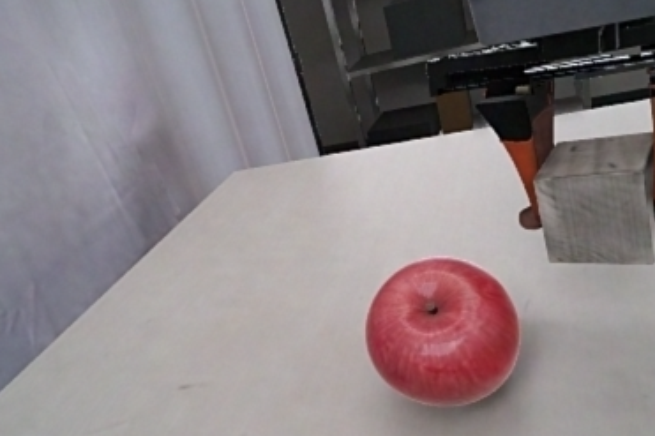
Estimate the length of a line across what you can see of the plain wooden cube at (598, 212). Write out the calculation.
True size: about 6.6 cm
Opposite edges: (591, 137), (604, 262)
Size in the image = sqrt((604 - 591)^2 + (262 - 137)^2) = 126 px
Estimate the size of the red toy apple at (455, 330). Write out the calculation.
True size: about 7.7 cm
Opposite edges: (365, 330), (520, 330)
Size in the image = 520 - 365 = 155 px
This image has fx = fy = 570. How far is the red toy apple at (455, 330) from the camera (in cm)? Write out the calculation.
Depth = focal length * true size / size in the image = 570 * 7.7 / 155 = 28.3 cm
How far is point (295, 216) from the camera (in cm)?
62.4
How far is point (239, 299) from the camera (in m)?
0.49
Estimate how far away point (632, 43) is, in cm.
23.4
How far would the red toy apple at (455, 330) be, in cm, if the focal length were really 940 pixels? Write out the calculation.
Depth = focal length * true size / size in the image = 940 * 7.7 / 155 = 46.7 cm
